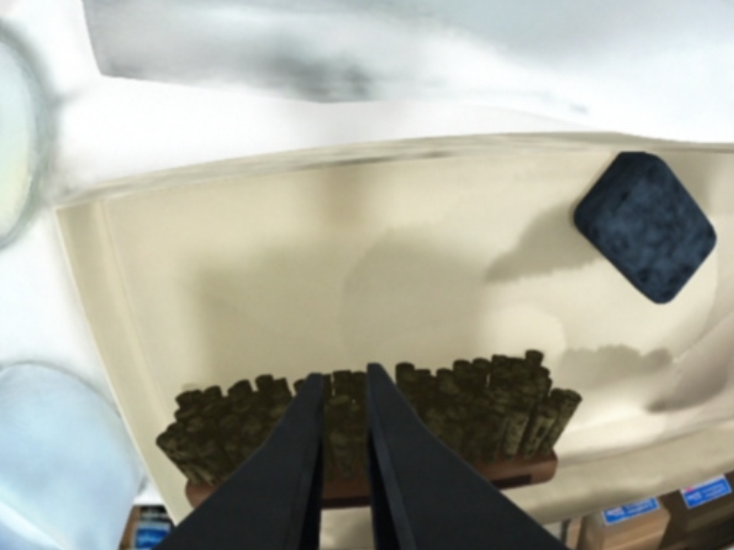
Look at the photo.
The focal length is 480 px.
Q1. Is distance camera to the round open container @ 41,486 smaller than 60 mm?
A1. no

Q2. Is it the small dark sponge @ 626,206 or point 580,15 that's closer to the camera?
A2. point 580,15

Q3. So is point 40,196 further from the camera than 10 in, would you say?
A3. no

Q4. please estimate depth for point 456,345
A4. ~18.2 cm

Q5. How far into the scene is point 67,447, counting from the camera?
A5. ~15.5 cm

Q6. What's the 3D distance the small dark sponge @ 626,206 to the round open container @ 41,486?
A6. ~22.4 cm

